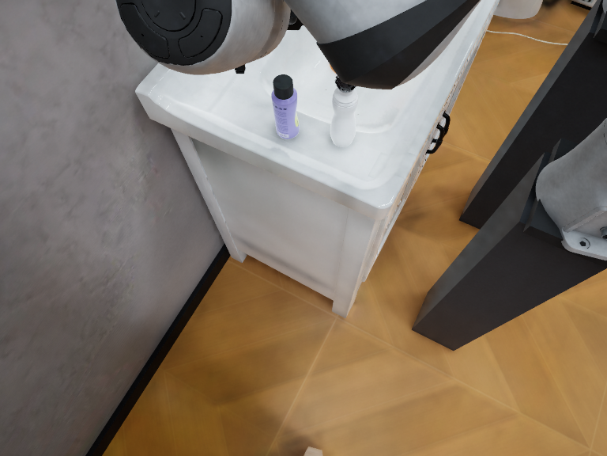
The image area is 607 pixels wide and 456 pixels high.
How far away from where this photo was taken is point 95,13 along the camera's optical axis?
0.614 meters

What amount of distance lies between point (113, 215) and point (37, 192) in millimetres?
197

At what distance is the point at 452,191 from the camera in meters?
1.573

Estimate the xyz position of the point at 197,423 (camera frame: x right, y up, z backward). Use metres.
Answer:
(-0.313, -0.578, -1.276)

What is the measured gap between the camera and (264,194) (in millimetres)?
898

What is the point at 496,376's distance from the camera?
1.307 meters

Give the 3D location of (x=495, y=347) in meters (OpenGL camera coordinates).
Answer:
(0.600, -0.373, -1.341)

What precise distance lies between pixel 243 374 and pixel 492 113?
4.465 ft

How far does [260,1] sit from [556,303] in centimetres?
146.3

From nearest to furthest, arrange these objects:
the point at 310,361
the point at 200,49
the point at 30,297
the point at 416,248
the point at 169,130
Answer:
the point at 200,49
the point at 30,297
the point at 169,130
the point at 310,361
the point at 416,248

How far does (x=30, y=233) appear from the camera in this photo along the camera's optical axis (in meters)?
0.682

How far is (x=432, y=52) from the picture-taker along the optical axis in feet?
0.877

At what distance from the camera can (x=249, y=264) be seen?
58.25 inches

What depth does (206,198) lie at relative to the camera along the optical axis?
1.096 m

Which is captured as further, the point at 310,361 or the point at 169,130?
the point at 310,361

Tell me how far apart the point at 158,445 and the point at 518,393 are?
1074mm
